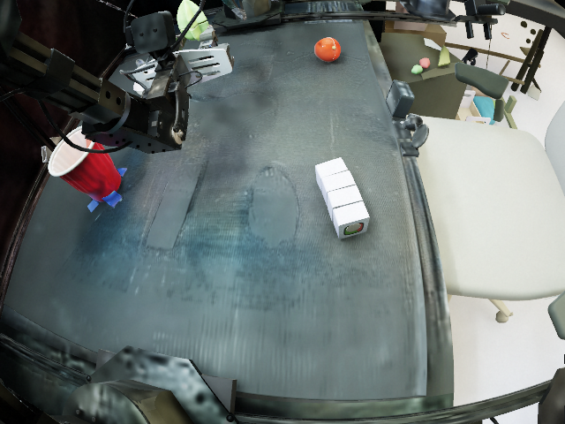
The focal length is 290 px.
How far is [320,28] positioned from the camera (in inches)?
24.85

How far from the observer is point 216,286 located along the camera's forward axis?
34.0 cm

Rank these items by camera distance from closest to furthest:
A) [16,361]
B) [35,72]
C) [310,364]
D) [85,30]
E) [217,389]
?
[35,72]
[217,389]
[310,364]
[16,361]
[85,30]

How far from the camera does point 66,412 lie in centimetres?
18.1

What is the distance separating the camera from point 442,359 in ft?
0.84

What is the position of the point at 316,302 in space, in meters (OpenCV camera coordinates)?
(0.038, 0.101, 0.314)

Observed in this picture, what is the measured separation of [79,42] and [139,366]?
80.9cm

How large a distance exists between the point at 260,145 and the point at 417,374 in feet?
1.25

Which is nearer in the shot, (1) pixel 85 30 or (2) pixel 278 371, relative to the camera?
(2) pixel 278 371

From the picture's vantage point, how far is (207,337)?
12.15 inches

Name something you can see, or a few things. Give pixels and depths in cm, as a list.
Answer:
- white sushi roll (339, 196): 33.4 cm
- red fruit (325, 55): 51.2 cm
- white block (340, 166): 35.6 cm

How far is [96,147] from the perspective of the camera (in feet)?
1.21

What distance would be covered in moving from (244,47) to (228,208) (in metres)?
0.46

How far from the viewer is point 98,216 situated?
0.43 m

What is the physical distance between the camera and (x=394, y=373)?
0.854ft

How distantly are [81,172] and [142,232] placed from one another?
0.13 meters

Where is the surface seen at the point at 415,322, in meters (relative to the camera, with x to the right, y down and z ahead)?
(0.147, 0.123, 0.283)
